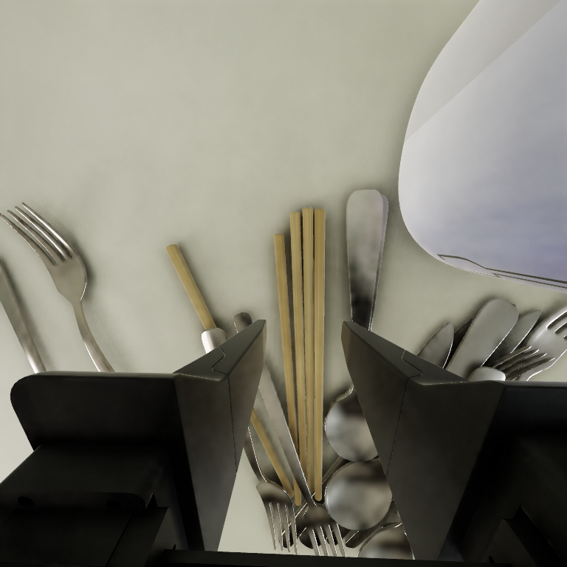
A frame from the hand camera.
Question: How much farther off is the silver utensil located at [266, 490] than the chopstick located at [196, 294]?
Answer: 1.2 inches

Question: Give the depth of the spot at pixel [170, 299] relative to the camera.
Answer: 5.8 inches

Question: Checking: how far is the chopstick located at [196, 294] from the spot at pixel [224, 531]?
Answer: 8.0 inches

Question: Depth of the spot at pixel [301, 239] from the viewer?
Answer: 5.3 inches

